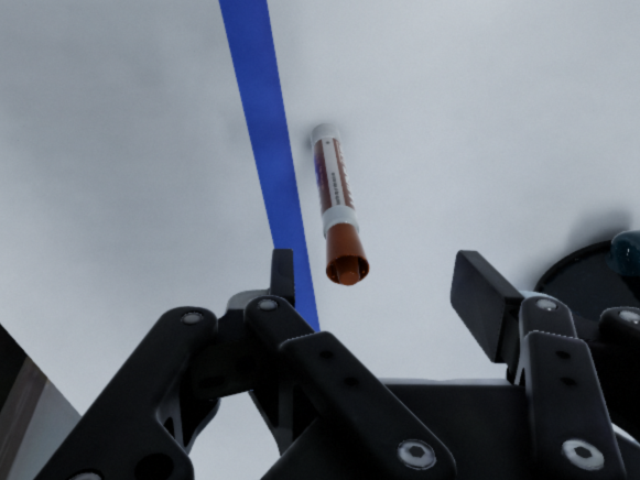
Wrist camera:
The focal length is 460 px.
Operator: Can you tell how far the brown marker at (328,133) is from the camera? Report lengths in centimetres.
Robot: 26.8cm
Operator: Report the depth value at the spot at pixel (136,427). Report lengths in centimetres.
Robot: 7.8cm
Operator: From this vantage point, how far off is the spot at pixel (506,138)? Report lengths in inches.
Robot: 11.7in
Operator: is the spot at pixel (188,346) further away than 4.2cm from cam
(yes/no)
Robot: Yes
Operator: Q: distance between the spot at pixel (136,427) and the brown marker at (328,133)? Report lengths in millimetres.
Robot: 215mm
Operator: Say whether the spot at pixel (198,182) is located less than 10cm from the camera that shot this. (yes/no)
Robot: No
